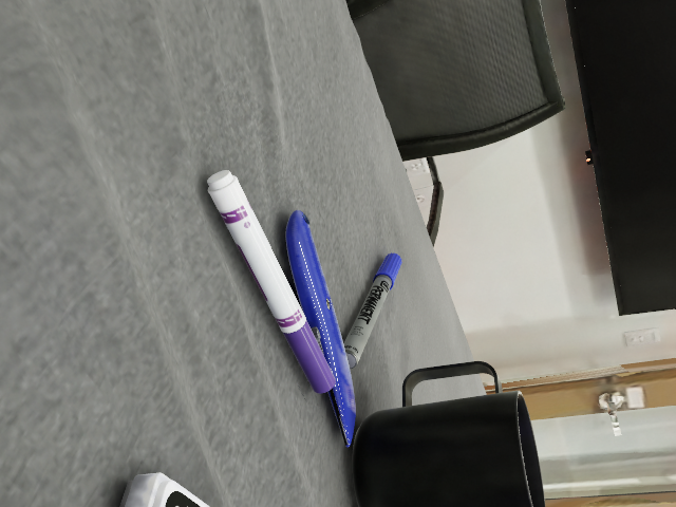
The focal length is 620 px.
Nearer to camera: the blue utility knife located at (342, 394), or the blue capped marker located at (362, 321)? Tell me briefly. The blue utility knife is closest.
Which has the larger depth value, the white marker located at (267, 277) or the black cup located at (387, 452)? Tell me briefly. The black cup is further away.
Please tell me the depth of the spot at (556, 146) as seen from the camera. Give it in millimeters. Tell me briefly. Maybe 1913 mm.
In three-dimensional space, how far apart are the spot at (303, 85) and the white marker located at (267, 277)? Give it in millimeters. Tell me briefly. They're about 190 mm apart.
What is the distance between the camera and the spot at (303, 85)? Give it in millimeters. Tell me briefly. 445 mm from the camera.
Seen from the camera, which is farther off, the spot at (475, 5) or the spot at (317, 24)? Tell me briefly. The spot at (475, 5) is farther.
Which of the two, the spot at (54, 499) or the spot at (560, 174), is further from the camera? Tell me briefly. The spot at (560, 174) is the more distant one.
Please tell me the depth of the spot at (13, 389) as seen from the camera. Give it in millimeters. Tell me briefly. It's about 176 mm away.
